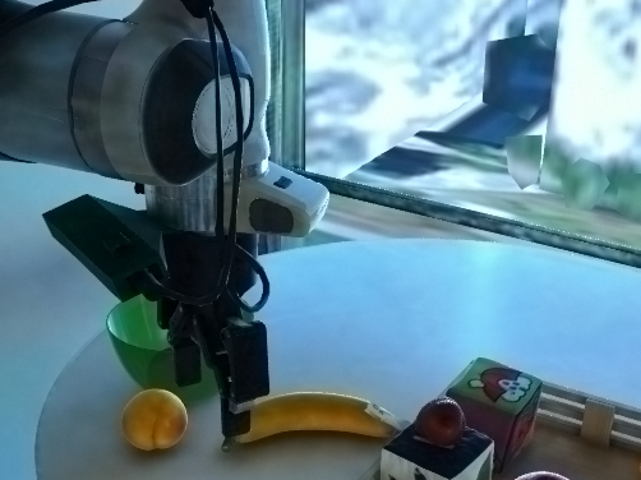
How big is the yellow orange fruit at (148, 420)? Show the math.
Actual size ≈ 6.2 cm
Endpoints: (121, 420), (187, 420)
Size in pixels = 187 − 121 = 66 px
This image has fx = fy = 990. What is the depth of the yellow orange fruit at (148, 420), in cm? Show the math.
Distance = focal length × actual size / size in pixels = 990 × 6.2 / 66 = 93.0 cm
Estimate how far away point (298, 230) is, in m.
0.705
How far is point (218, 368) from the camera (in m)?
0.755
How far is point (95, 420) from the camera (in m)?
1.032
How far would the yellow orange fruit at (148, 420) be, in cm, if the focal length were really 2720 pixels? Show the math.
Distance = focal length × actual size / size in pixels = 2720 × 6.2 / 66 = 255.5 cm
